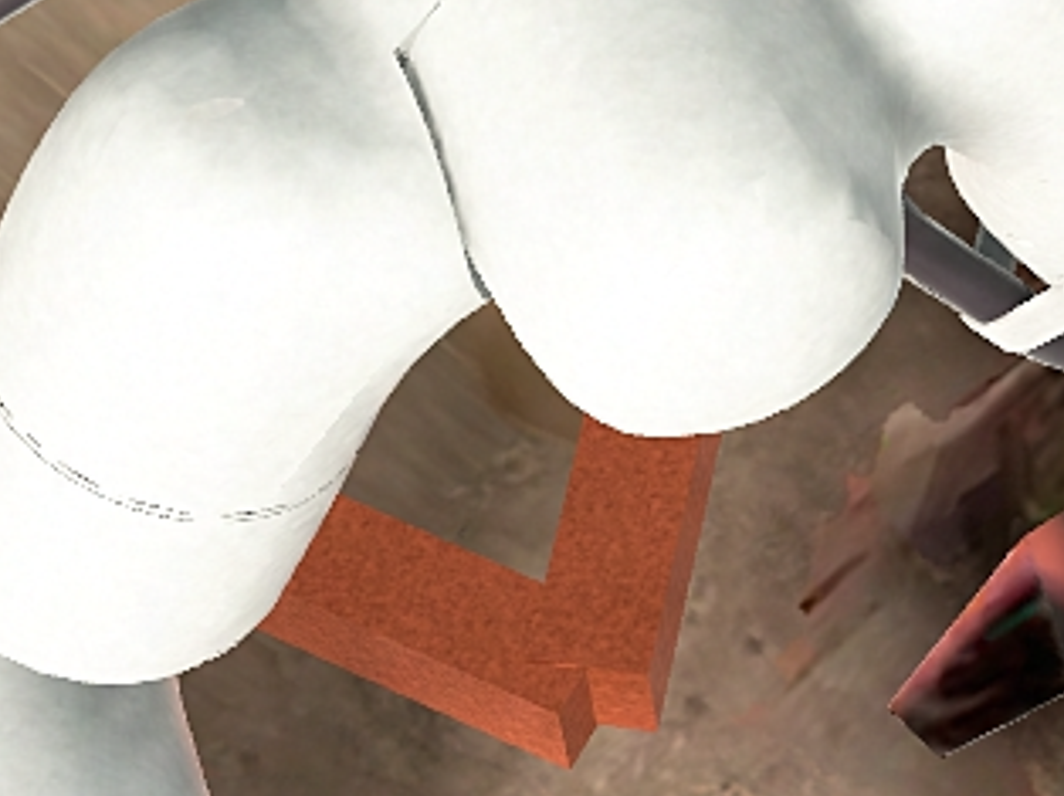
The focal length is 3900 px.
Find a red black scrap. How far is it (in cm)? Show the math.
Pixel: (1028, 611)
Opposite edges: (972, 602), (1048, 704)
Apparent size = sqrt((1048 - 972)**2 + (704 - 602)**2) = 127 px
True size ~ 5.2 cm
Depth = focal length * true size / apparent size = 3900 * 5.2 / 127 = 159.7 cm
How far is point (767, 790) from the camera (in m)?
1.56
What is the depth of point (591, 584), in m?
1.43
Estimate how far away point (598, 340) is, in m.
0.95
